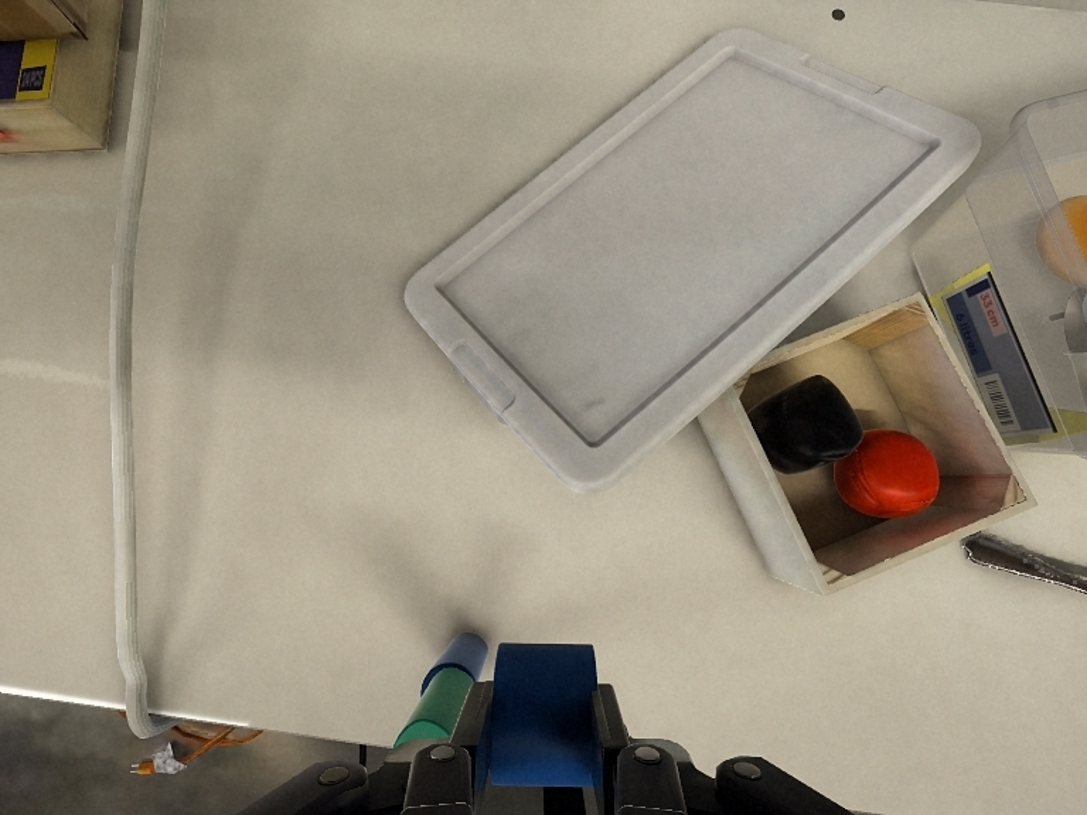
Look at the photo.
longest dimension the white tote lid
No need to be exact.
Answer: 0.33 m
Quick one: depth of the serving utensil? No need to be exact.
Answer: 0.32 m
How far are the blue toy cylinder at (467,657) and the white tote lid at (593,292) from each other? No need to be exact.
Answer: 0.23 m
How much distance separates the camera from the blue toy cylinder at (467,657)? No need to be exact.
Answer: 0.28 m
